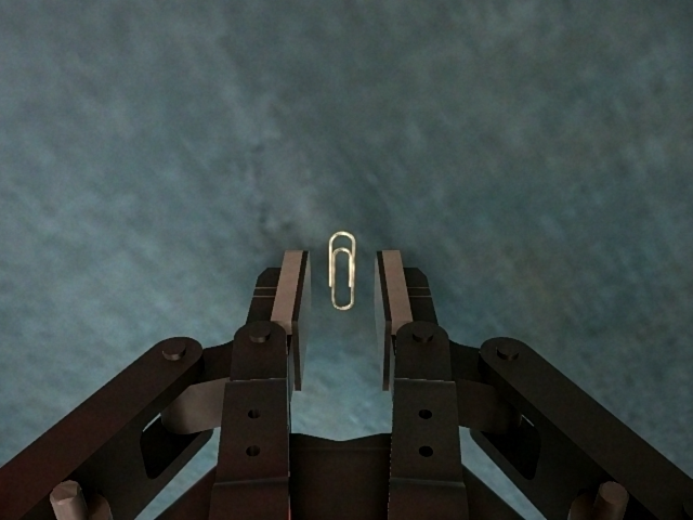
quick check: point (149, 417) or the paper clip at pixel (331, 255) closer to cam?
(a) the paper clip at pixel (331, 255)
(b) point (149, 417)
(b) point (149, 417)

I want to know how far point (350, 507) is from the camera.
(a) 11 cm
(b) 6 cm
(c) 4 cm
(a) 11 cm

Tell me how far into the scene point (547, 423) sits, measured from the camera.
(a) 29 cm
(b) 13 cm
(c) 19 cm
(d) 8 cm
(b) 13 cm

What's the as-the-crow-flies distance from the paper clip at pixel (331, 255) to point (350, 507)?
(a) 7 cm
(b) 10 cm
(b) 10 cm

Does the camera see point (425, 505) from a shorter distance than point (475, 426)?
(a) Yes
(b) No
(a) Yes

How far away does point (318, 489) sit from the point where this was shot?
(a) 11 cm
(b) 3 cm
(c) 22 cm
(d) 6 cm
(a) 11 cm

